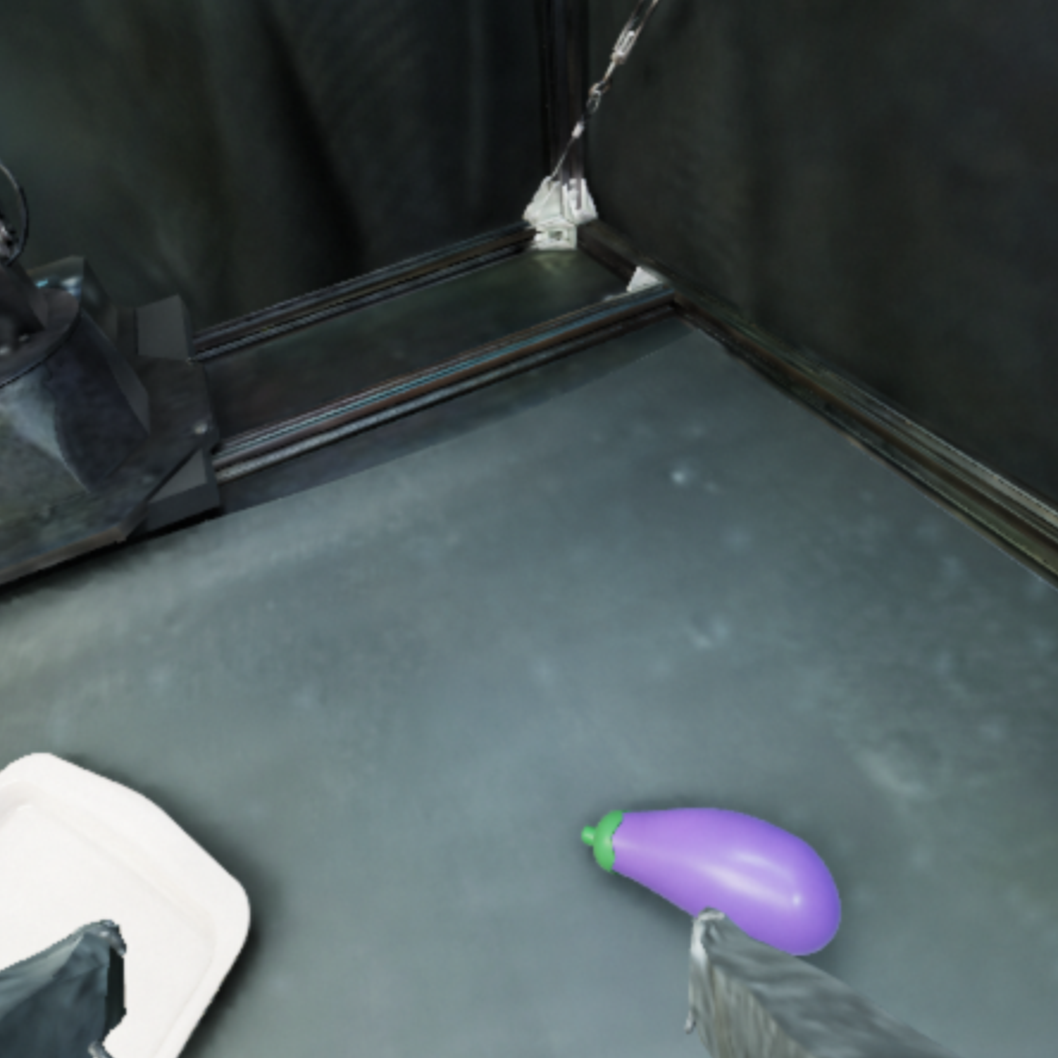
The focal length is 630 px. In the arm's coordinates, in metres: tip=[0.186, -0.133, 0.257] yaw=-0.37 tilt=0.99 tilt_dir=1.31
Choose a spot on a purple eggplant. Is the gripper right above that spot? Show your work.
Purple eggplant: pixel (778, 904)
Going straight down, the gripper lands at: (522, 1037)
Error right in the picture ≈ 0.078 m
Error up in the picture ≈ 0.027 m
Picture right, in the arm's axes = (cos(yaw), sin(yaw)) = (cos(-0.37), sin(-0.37)) = (0.932, -0.362)
Picture up, in the arm's axes = (-sin(yaw), cos(yaw)) = (0.362, 0.932)
Move = error right * picture right + error up * picture up = 0.078 * (0.932, -0.362) + 0.027 * (0.362, 0.932) = (0.082, -0.003) m
Target = tip + move = (0.186, -0.133) + (0.082, -0.003) = (0.268, -0.136) m
Length of the move = sqrt(0.082^2 + (-0.003)^2) = 0.082 m
Lined up (within 0.02 m)? 0.082 >= 0.02, so no
